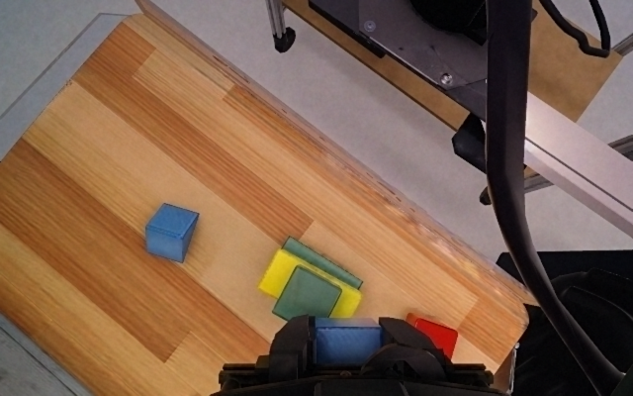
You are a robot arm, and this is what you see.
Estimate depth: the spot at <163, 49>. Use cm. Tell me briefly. Its depth is about 34.4 centimetres.
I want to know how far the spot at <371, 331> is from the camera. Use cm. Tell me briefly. Estimated at 18.5 centimetres.
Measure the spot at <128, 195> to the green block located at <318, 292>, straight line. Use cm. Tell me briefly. Around 18.3 centimetres, point to point.
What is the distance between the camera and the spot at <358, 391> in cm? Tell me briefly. It's roughly 12.7 centimetres from the lens.
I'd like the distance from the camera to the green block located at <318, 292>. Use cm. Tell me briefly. I'd estimate 23.2 centimetres.
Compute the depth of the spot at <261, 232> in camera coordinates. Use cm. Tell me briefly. Around 32.4 centimetres.
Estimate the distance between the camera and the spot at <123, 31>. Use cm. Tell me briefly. I'd estimate 34.7 centimetres.
